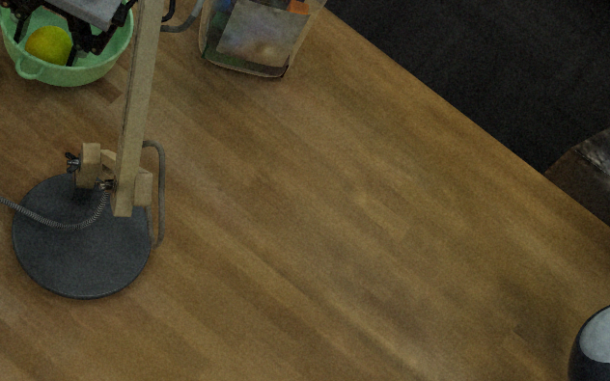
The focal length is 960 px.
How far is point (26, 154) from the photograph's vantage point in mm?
1041

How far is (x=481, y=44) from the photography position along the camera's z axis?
247.3 centimetres

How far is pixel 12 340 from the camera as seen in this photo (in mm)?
938

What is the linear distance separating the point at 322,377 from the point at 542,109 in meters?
1.57

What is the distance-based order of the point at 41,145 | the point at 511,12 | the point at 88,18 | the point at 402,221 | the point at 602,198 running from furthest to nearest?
1. the point at 511,12
2. the point at 602,198
3. the point at 402,221
4. the point at 41,145
5. the point at 88,18

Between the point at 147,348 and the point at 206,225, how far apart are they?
164mm

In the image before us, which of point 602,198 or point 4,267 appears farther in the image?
point 602,198

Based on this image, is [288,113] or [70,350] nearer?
[70,350]

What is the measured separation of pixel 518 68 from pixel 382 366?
156.5 centimetres

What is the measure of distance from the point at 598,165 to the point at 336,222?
0.35 metres

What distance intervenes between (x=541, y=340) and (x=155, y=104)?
538mm

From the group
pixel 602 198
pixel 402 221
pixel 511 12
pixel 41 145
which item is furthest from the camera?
pixel 511 12

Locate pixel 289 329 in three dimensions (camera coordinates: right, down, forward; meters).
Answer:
(-0.018, 0.152, 1.049)

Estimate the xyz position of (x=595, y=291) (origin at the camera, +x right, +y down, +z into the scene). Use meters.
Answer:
(0.360, 0.126, 1.218)

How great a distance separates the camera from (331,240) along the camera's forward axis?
112.2cm

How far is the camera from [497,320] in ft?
3.76

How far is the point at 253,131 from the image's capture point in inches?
45.65

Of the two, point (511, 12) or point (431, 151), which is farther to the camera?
point (511, 12)

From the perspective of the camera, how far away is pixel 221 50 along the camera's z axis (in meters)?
1.15

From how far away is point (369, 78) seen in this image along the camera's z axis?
1263 mm

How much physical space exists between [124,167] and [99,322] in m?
0.27

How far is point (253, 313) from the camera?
104.3 cm

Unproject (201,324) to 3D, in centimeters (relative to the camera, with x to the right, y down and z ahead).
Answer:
(-11.1, 14.3, 101.6)
